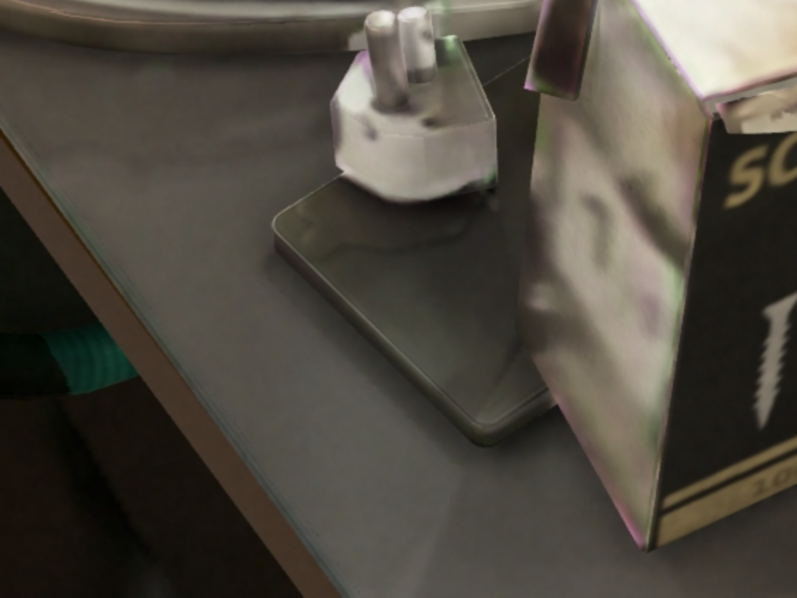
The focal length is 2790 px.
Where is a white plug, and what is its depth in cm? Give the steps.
Location: (402, 112)
Edge pixels: (403, 10), (421, 200)
Size in pixels = √((421 − 403)² + (200 − 10)²) = 191 px
True size ≈ 4.0 cm
Distance from the camera = focal length × true size / size in pixels = 2790 × 4.0 / 191 = 58.4 cm
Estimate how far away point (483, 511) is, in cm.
53.4
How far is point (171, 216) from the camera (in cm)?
58.2
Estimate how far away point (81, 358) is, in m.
1.005
